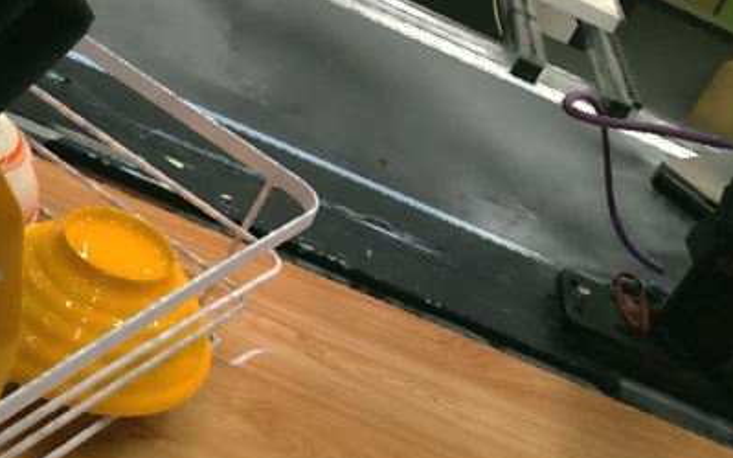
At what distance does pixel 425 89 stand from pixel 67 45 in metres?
0.758

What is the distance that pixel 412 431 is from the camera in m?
0.638

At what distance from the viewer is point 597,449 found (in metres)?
0.706

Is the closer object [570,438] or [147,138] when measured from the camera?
[570,438]

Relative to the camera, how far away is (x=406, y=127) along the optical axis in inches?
38.79

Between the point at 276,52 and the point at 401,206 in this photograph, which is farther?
the point at 276,52

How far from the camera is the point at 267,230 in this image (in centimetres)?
74.9

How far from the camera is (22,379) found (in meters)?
0.486

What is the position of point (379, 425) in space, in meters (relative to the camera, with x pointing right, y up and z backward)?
(0.007, -0.109, -0.629)

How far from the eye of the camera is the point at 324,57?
1037 millimetres

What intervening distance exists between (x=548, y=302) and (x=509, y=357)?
100 millimetres

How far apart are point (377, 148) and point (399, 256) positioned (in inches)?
6.04

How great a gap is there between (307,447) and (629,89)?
2.605 feet

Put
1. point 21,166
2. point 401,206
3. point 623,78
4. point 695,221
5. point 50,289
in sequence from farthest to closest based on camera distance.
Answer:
point 623,78 > point 695,221 > point 401,206 > point 21,166 > point 50,289

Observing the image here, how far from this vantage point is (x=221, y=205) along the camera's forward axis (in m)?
0.751

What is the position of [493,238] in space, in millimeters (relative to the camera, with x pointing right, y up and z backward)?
(97, -7, -880)

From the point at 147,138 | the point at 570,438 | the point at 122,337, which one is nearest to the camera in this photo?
the point at 122,337

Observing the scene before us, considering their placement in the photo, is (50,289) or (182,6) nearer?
(50,289)

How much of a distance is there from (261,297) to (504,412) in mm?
163

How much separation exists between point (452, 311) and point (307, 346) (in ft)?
0.470

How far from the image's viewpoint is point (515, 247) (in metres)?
0.884

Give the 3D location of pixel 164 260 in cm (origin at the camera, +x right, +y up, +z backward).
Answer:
(-9.7, -1.5, -53.8)

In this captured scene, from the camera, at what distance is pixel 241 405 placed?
0.591m
